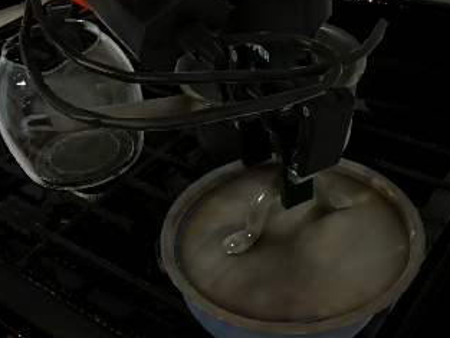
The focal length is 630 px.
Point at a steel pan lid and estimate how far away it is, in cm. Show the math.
Location: (317, 255)
Edge pixels: (161, 233), (424, 255)
Size in the image = sqrt((424 - 161)**2 + (255 - 233)**2) = 264 px
Real size ~ 19.3 cm
Depth = focal length * real size / size in the image = 630 * 19.3 / 264 = 46.1 cm
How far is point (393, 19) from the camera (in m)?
0.811
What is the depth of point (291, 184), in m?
0.407
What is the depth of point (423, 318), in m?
0.583
